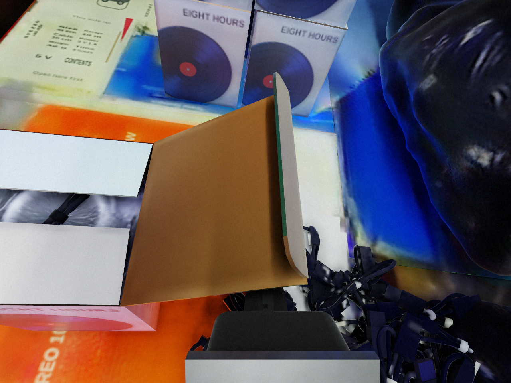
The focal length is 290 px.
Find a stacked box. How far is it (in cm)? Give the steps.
Position in the image: (195, 65)
Opposite edges: (160, 54), (244, 54)
Apparent size = 244 - 160 = 84 px
Actual size: about 9.2 cm
Depth = focal length * actual size / apparent size = 290 * 9.2 / 84 = 31.8 cm
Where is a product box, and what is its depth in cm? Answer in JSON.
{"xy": [245, 199], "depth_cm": 12.6}
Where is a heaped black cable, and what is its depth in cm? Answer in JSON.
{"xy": [333, 307], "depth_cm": 23.4}
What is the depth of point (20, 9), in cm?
128.0
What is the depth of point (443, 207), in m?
0.294
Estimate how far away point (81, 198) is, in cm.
16.6
